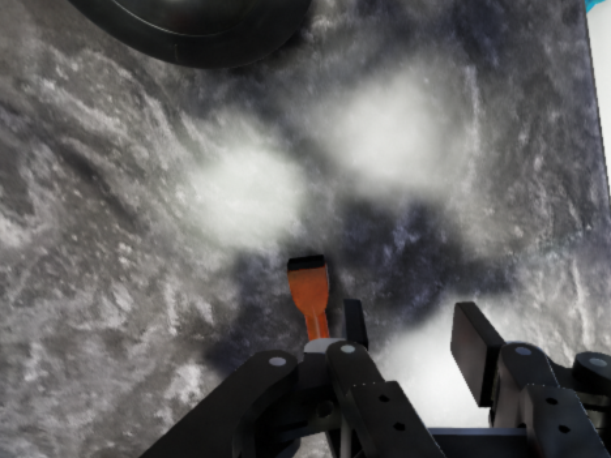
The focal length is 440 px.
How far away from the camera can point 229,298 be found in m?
0.230

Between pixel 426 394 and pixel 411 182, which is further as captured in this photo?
pixel 426 394

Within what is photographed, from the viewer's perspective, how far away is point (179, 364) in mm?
242

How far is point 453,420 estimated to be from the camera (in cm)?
23.4

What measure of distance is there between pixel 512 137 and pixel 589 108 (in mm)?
35

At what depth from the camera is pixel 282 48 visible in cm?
20.0

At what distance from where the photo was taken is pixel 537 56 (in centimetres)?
18.9

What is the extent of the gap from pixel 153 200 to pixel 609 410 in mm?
200

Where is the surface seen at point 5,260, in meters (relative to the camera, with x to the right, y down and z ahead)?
(-0.148, 0.017, 0.237)

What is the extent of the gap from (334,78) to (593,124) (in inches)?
4.61

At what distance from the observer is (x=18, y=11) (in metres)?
0.208

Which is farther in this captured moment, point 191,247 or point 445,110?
point 191,247

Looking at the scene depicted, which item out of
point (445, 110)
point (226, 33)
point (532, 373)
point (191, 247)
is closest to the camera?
point (532, 373)

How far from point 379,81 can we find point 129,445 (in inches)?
9.46

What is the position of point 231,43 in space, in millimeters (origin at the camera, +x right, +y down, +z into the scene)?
(-25, -66, 173)

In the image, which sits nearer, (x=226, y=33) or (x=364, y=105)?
(x=226, y=33)

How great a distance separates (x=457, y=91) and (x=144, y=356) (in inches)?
8.10

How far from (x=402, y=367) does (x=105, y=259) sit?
0.533ft

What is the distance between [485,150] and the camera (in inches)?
7.88

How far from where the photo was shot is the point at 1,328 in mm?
246

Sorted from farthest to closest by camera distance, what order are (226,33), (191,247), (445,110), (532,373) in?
(191,247) > (445,110) > (226,33) > (532,373)

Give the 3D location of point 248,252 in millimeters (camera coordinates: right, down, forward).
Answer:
(-27, 12, 223)

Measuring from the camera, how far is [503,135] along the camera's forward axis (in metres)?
0.198
